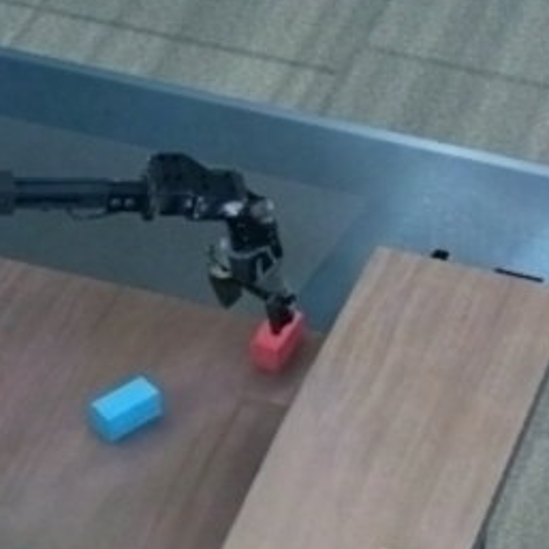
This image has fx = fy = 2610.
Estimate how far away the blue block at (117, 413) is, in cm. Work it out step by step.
True size ≈ 6.9 cm
Edge pixels: (94, 426), (158, 391)
Size in the image = √((158 - 94)² + (426 - 391)²) = 73 px
Depth = focal length · true size / size in the image = 2610 · 6.9 / 73 = 246.7 cm
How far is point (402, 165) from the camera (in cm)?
266.3
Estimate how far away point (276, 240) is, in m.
2.39
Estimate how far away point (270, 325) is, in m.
2.47
